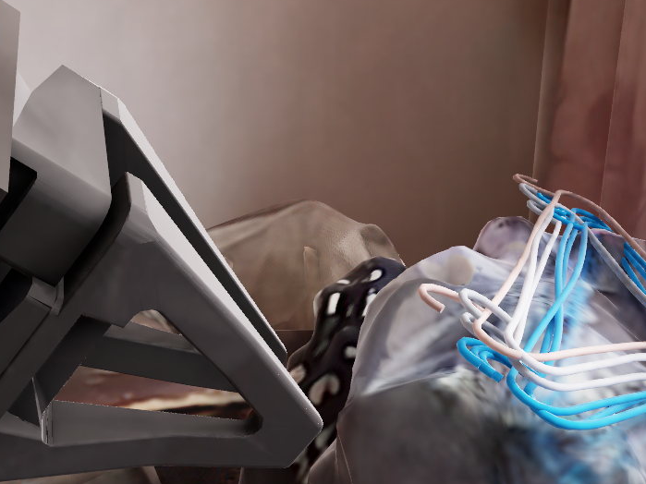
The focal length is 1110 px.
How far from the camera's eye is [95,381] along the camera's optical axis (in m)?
0.82

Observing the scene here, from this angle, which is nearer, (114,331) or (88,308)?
(88,308)

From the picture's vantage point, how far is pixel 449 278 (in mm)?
747

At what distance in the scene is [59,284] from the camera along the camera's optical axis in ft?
0.67

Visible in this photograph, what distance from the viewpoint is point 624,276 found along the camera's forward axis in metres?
0.78

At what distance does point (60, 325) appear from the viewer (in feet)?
0.66

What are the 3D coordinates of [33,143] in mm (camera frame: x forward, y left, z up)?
(199, 52, 18)

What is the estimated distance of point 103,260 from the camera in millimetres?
195

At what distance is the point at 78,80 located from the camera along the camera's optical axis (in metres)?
0.25

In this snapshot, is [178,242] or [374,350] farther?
[374,350]

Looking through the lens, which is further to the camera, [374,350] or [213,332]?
[374,350]

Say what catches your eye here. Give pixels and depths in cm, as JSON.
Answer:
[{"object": "plastic clothes hanger", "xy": [616, 399], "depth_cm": 56.1}]

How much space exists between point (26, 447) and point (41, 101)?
72 mm

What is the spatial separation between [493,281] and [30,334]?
0.54 m

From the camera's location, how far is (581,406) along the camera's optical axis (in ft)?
1.75

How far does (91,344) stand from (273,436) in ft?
0.17

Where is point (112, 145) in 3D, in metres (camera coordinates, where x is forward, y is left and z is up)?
(0.246, 0.047, 0.021)

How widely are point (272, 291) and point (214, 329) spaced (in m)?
1.09
